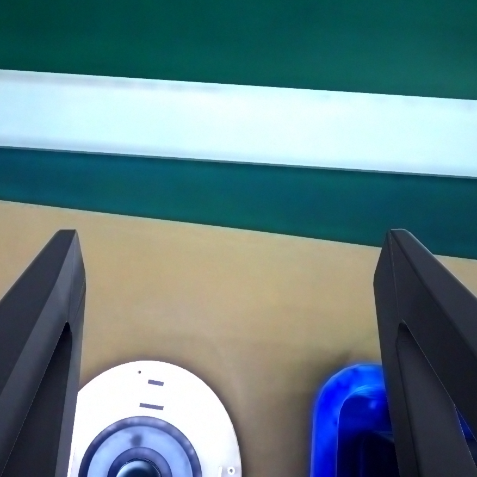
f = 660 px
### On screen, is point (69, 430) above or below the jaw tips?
below

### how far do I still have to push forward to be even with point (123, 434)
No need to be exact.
~0.04 m

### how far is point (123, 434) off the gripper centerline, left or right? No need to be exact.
left by 0.03 m

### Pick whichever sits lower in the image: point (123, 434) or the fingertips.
point (123, 434)

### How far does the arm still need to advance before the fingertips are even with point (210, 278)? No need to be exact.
~0.10 m

